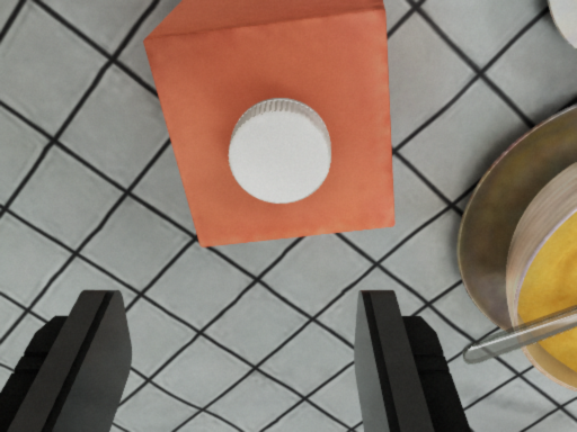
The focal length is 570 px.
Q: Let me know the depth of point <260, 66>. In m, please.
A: Approximately 0.160 m.
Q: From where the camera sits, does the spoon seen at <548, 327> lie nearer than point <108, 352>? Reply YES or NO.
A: NO.
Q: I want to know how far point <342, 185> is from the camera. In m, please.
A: Looks like 0.179 m.
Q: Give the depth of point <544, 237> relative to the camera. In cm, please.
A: The camera is 20.2 cm from point <544, 237>.
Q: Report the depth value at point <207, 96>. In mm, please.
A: Its depth is about 165 mm.
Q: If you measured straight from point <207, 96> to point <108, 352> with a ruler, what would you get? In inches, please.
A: 3.3 in
